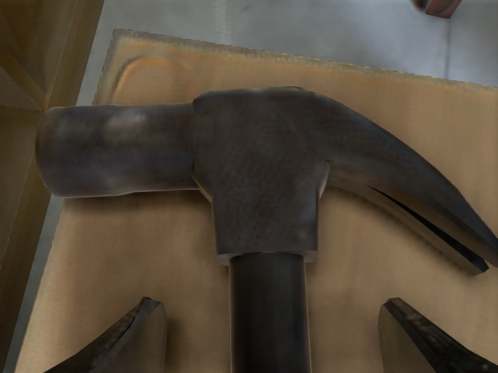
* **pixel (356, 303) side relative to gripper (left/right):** right
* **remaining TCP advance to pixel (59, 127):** 39 millimeters
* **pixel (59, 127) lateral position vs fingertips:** left 56 millimeters
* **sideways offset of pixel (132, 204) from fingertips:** left 41 millimeters
